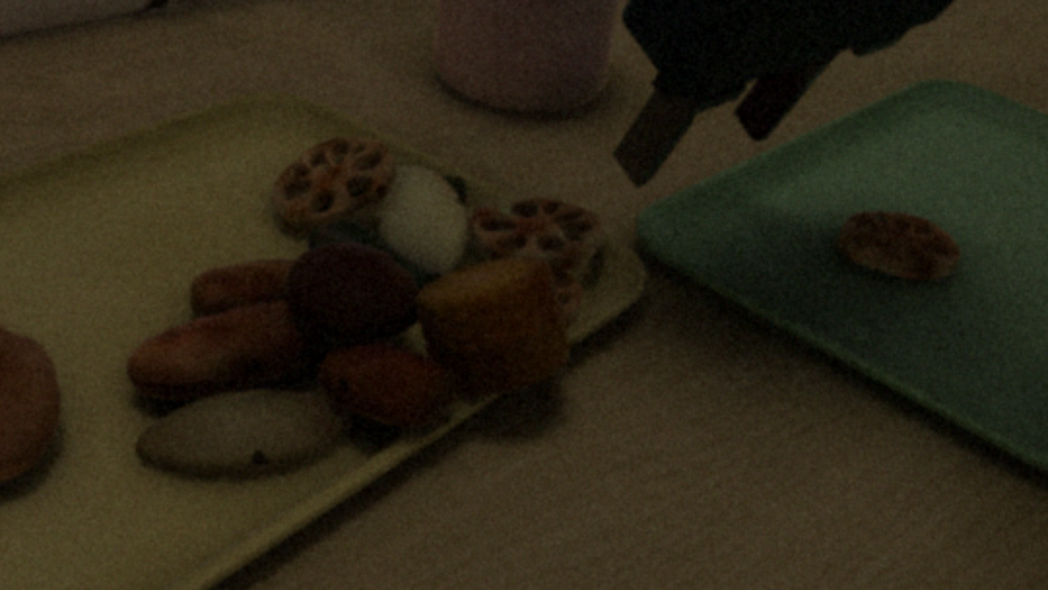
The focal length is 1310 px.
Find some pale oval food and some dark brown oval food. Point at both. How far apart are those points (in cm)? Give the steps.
Pale oval food: pixel (233, 437), depth ≈ 40.3 cm
Dark brown oval food: pixel (325, 274), depth ≈ 43.5 cm
Offset in the image plane ≈ 5.7 cm
Depth offset = 43.5 - 40.3 = 3.2 cm
Distance = √(offset in the image plane² + depth offset²) = √(5.7² + 3.2²) = 6.5 cm
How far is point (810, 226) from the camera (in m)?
0.594
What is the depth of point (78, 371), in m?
0.435
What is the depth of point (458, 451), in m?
0.434
